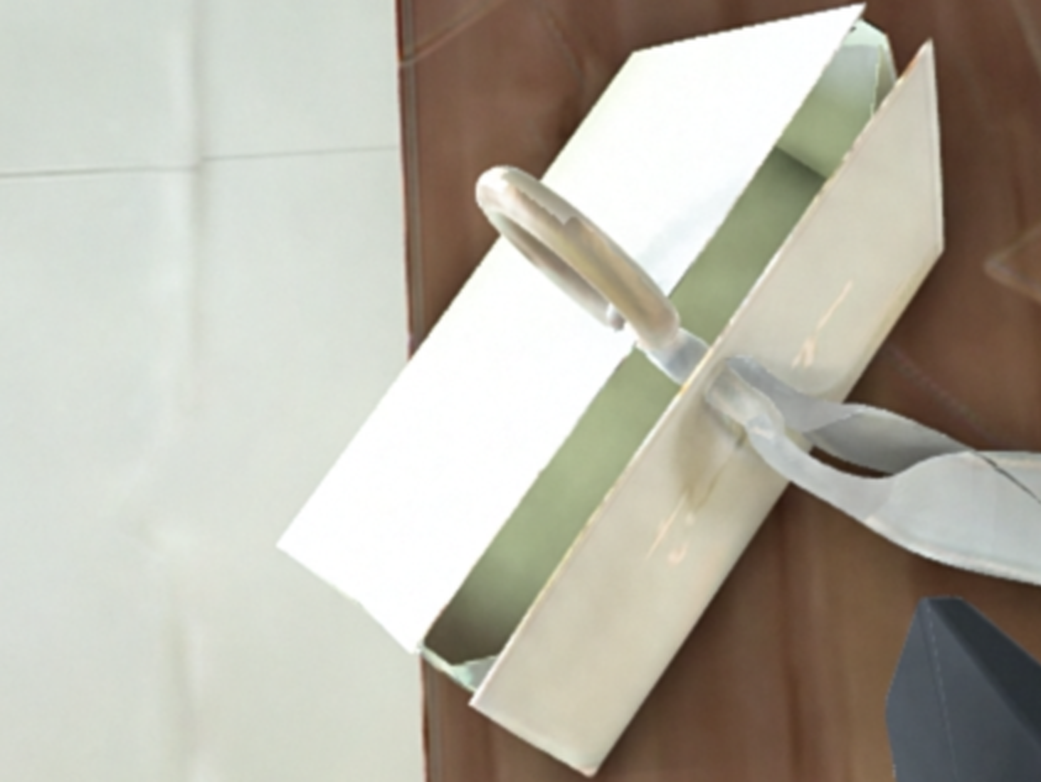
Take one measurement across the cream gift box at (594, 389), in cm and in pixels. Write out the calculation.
Real size ≈ 14.3 cm
Edge pixels: (419, 653), (850, 7)
Apparent size = √((850 − 419)² + (653 − 7)²) = 777 px
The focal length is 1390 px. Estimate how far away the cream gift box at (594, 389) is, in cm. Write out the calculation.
Depth = focal length × real size ÷ apparent size = 1390 × 14.3 ÷ 777 = 25.6 cm
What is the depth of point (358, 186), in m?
1.23
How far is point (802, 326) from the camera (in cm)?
23.8
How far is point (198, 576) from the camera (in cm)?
116.3
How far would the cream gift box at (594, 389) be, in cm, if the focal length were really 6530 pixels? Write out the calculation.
Depth = focal length × real size ÷ apparent size = 6530 × 14.3 ÷ 777 = 120.2 cm
